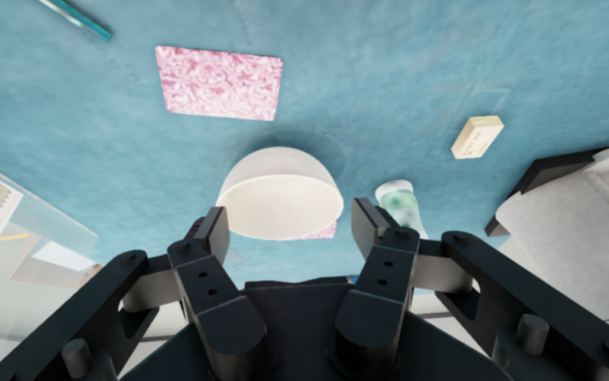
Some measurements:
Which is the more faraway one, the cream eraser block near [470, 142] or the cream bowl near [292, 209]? cream bowl
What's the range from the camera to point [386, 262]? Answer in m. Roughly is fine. 0.09
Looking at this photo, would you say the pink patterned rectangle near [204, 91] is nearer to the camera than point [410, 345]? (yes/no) no
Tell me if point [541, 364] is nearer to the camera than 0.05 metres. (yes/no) no
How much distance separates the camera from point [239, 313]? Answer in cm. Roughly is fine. 6
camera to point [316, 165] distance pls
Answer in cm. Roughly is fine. 25
